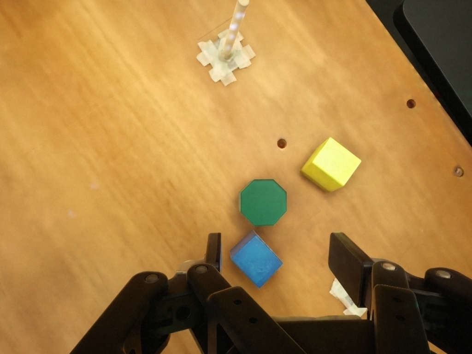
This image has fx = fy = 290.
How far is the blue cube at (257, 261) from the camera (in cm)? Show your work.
Actual size ≈ 4.1 cm
Opposite edges: (239, 241), (271, 275)
Size in the image = √((271 − 239)² + (275 − 241)²) = 47 px
Depth = focal length × actual size ÷ size in the image = 290 × 4.1 ÷ 47 = 25.3 cm
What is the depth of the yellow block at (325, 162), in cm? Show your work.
Actual size ≈ 4.0 cm
Opposite edges: (313, 153), (348, 179)
Size in the image = √((348 − 313)² + (179 − 153)²) = 44 px
Depth = focal length × actual size ÷ size in the image = 290 × 4.0 ÷ 44 = 26.4 cm
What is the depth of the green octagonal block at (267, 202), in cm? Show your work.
Actual size ≈ 4.0 cm
Opposite edges: (238, 202), (286, 202)
Size in the image = 286 − 238 = 48 px
Depth = focal length × actual size ÷ size in the image = 290 × 4.0 ÷ 48 = 24.2 cm
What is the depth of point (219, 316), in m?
0.09
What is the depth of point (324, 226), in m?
0.27
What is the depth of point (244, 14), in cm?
19.0
